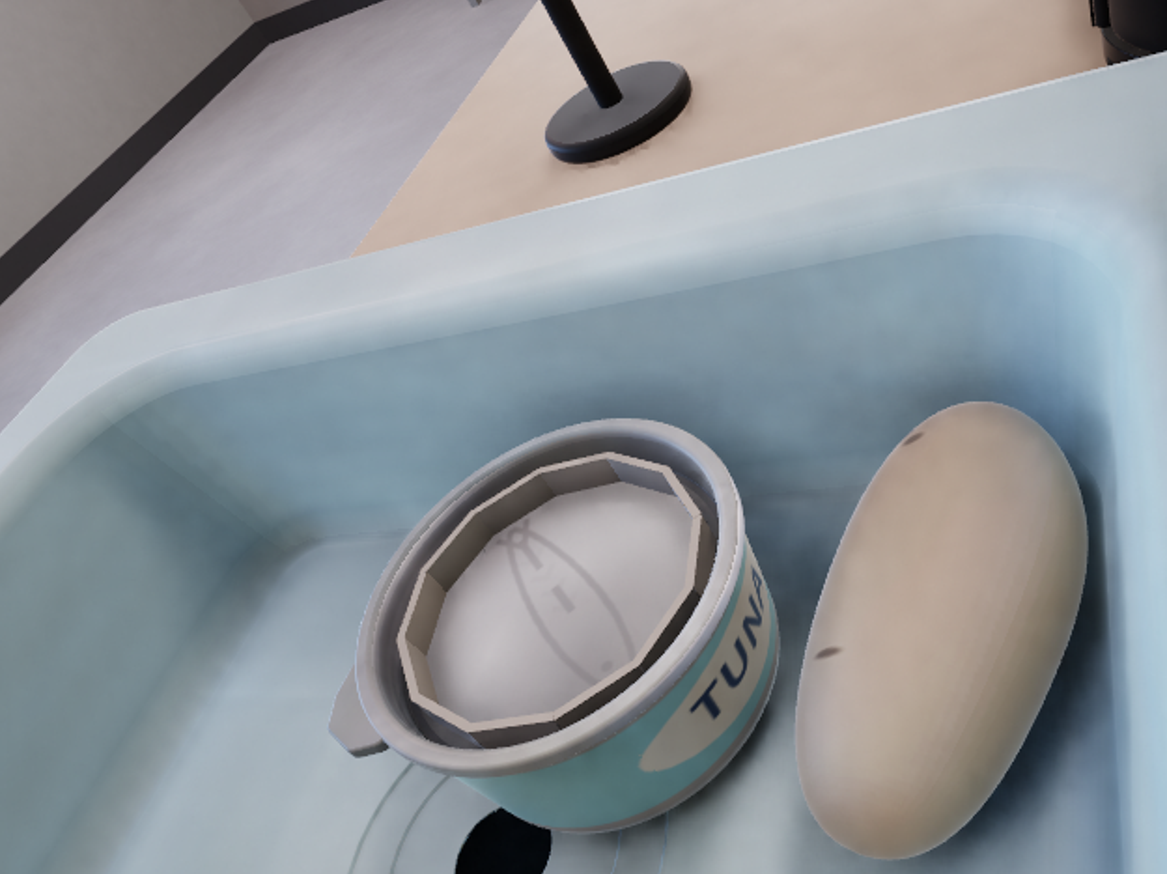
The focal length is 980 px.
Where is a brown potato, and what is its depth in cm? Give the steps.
Pixel: (990, 507)
Endpoints: (851, 849), (1025, 414)
Size in pixels = sqrt((1025 - 851)**2 + (849 - 414)**2) = 469 px
Actual size ~ 6.5 cm
Distance = focal length * actual size / size in pixels = 980 * 6.5 / 469 = 13.6 cm
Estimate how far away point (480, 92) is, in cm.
55.6
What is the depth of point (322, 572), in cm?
23.1
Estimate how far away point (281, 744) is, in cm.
19.8
